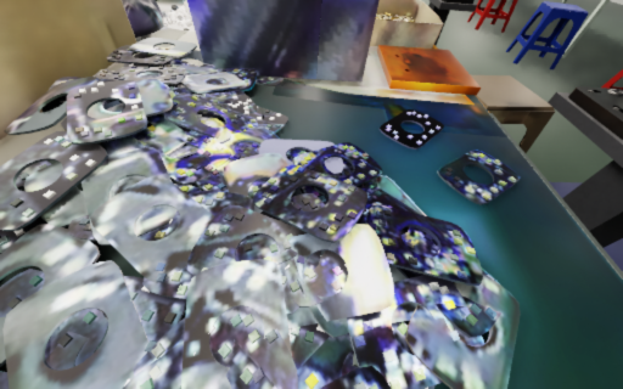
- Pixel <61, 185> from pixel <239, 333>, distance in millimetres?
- 126 millimetres.
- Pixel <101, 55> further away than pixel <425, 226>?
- Yes.
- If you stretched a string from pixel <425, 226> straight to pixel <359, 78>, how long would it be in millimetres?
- 204 millimetres.
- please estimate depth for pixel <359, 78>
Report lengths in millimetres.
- 277 millimetres.
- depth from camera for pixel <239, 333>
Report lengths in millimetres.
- 100 millimetres.
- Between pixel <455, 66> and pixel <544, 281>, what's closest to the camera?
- Pixel <544, 281>.
